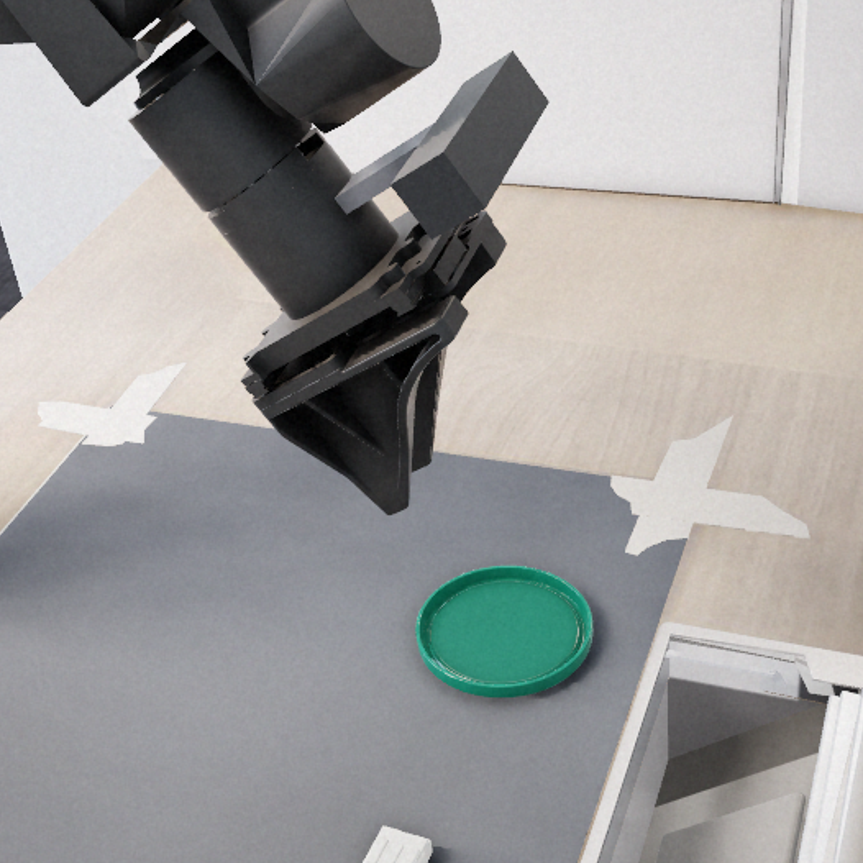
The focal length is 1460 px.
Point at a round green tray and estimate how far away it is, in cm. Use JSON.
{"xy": [463, 622], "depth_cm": 77.4}
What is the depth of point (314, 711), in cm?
74.3
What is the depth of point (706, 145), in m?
1.10
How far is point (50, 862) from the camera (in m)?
0.69
